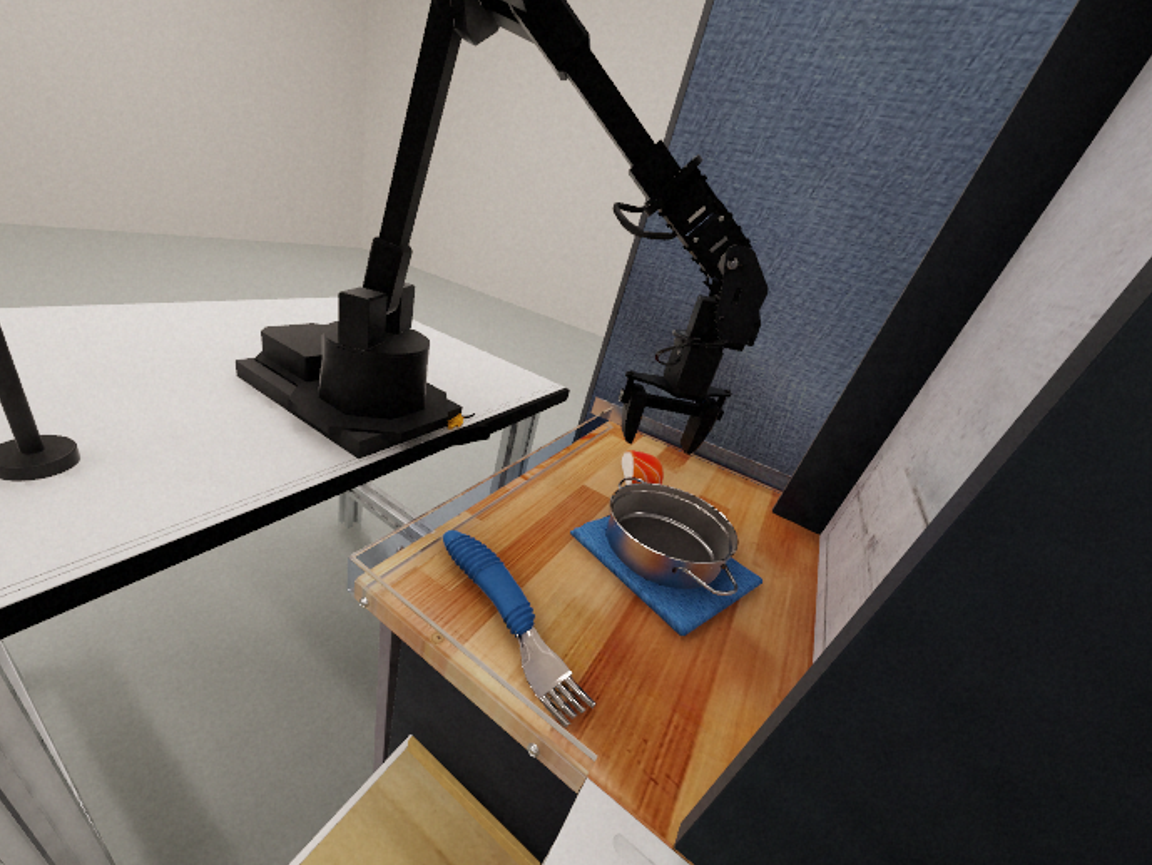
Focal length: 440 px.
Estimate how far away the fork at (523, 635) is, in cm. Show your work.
Physical size ≈ 13.7 cm
Opposite edges: (455, 530), (576, 716)
Apparent size = √((576 - 455)² + (716 - 530)²) = 222 px
Distance = focal length × physical size / apparent size = 440 × 13.7 / 222 = 27.2 cm
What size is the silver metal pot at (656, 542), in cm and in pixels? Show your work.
Physical size ≈ 9.6 cm
Opposite edges: (609, 521), (735, 553)
Apparent size = √((735 - 609)² + (553 - 521)²) = 130 px
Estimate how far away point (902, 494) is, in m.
0.294
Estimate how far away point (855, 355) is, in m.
0.433
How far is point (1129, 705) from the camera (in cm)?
9.6
